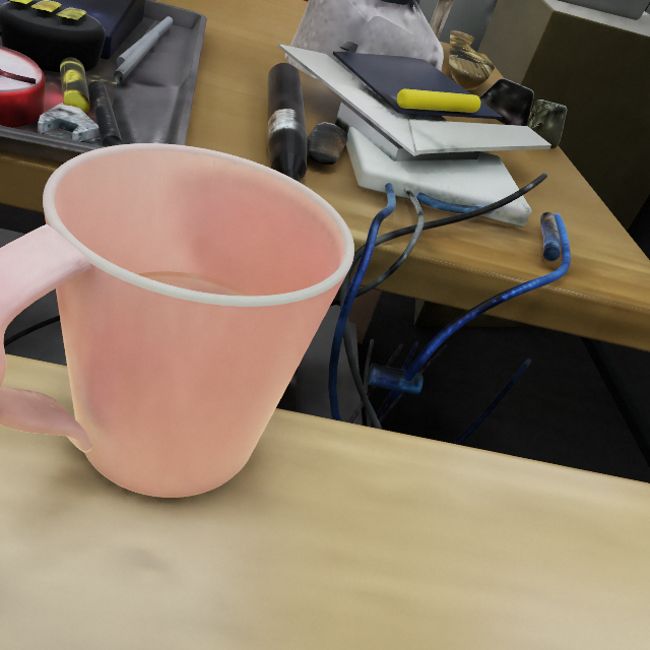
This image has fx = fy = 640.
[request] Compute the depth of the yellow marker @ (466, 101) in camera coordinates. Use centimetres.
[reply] 63.5 cm.
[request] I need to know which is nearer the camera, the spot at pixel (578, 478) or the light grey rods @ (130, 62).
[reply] The spot at pixel (578, 478).
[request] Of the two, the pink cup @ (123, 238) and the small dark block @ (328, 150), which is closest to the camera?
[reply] The pink cup.
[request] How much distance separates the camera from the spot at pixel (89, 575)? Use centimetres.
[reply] 13.4 cm.
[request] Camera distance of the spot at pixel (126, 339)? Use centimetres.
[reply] 11.6 cm.
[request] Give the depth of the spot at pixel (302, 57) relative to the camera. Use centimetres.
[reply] 68.4 cm.
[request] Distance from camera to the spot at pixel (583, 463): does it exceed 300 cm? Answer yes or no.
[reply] No.
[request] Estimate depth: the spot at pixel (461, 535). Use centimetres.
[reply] 16.9 cm.
